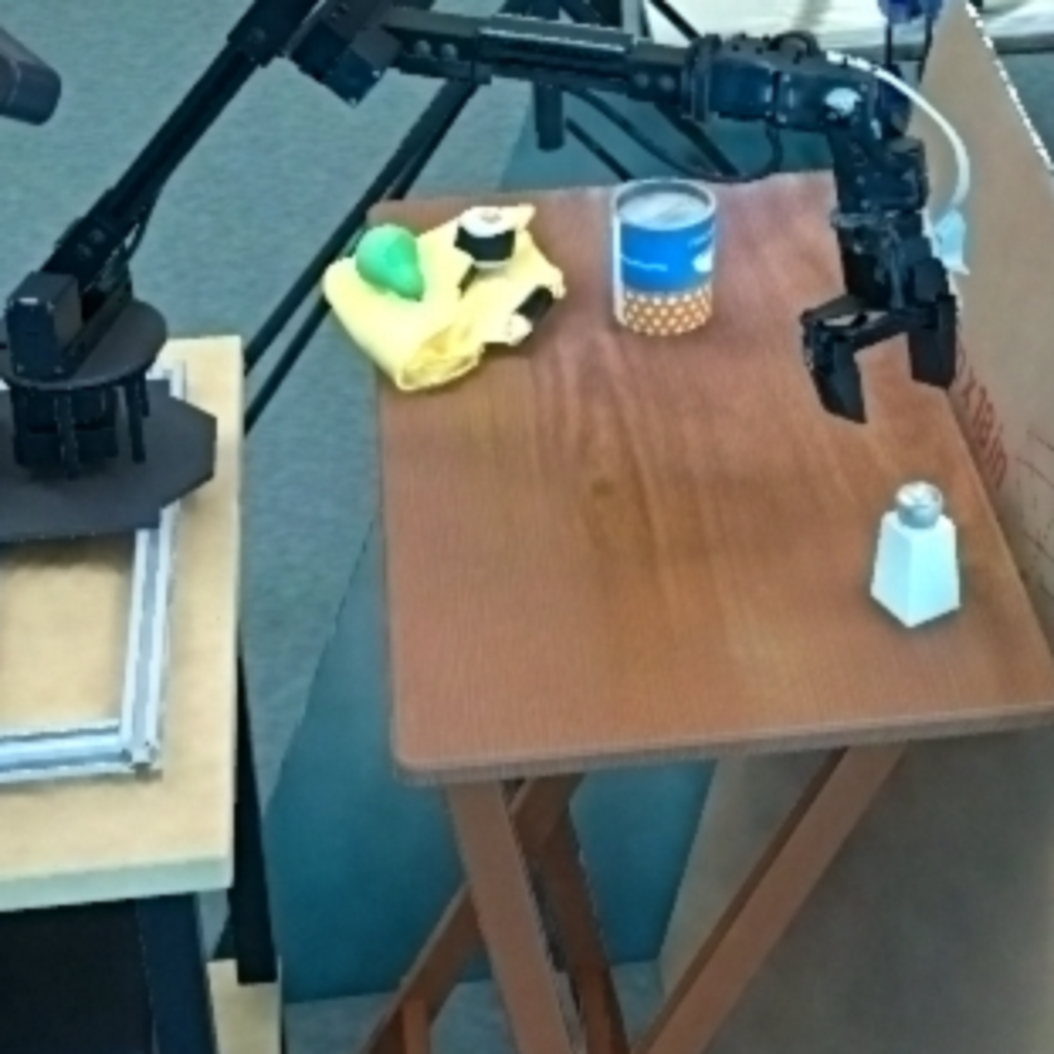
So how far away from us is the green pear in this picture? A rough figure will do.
1.8 m
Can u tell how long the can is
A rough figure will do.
0.1 m
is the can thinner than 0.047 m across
no
